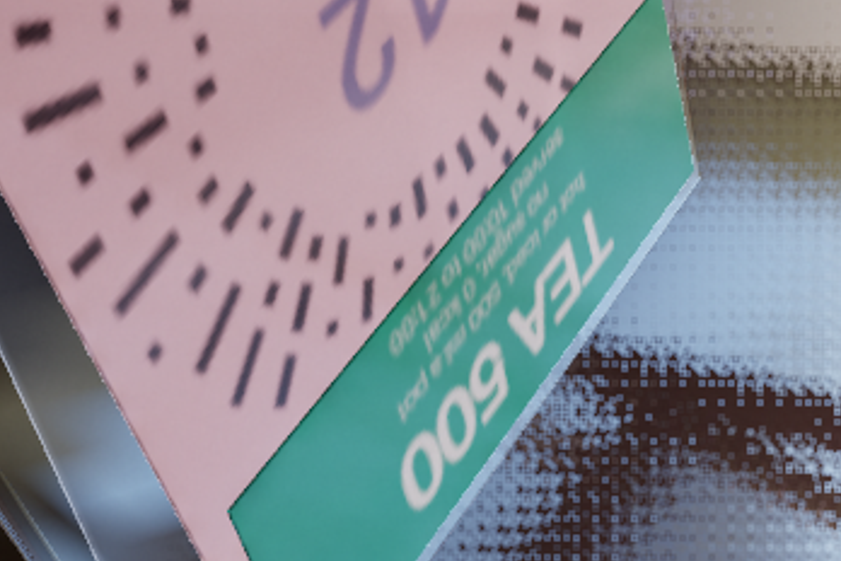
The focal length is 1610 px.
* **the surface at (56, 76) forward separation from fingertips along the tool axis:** 3.0 cm.
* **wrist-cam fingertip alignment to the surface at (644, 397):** Left by 0.5 cm and down by 5.3 cm.
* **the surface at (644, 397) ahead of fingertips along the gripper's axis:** 11.7 cm.
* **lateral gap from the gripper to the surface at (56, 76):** Left by 4.2 cm.
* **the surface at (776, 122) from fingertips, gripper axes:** Right by 1.3 cm, down by 2.4 cm and forward by 15.1 cm.
